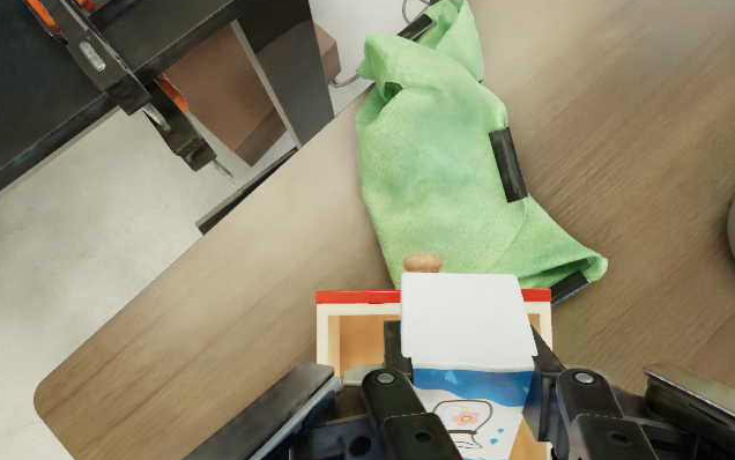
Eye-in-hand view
Q: The green cloth @ <436, 184> from the point at <2, 2>, distance? Round it.
A: 30 centimetres.
Q: Distance from the point at <482, 161> to the point at <347, 24>? Round it.
A: 91 centimetres.
Q: What's the depth of the point at <347, 24> in this frame? Round it.
A: 113 centimetres.
Q: Between the point at <2, 2> and the point at <82, 297>, what's closest to the camera?
A: The point at <2, 2>.
Q: 42 centimetres — is the green cloth @ <436, 184> closer than that to the camera? (Y/N)
A: Y.
Q: Which lies at a shorter distance from the camera: the point at <57, 195> or the point at <682, 305>?
A: The point at <682, 305>.
